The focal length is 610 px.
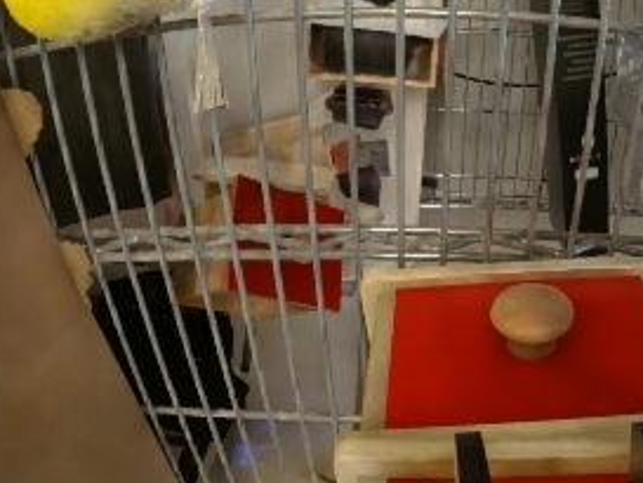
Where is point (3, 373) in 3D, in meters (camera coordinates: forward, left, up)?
(0.280, 0.166, -0.059)

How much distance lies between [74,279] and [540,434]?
252 millimetres

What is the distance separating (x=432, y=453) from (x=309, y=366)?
3.707ft

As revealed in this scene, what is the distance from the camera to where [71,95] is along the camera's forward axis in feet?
2.11

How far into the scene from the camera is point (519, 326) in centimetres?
20.9

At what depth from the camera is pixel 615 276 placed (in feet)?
0.84

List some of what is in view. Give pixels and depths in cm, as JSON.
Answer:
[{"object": "red drawer box", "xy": [526, 338], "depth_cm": 20.8}]

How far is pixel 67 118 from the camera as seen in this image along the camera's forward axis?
0.66 meters

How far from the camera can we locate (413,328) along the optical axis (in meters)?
0.25

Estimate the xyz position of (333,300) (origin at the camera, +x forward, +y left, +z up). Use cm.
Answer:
(53.2, -1.0, -5.2)

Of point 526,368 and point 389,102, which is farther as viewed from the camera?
point 389,102

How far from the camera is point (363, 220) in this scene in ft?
2.12

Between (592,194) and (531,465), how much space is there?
635 mm

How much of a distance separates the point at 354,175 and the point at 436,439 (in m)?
0.12

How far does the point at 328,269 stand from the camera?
535 mm

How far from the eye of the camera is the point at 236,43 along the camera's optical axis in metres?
0.66
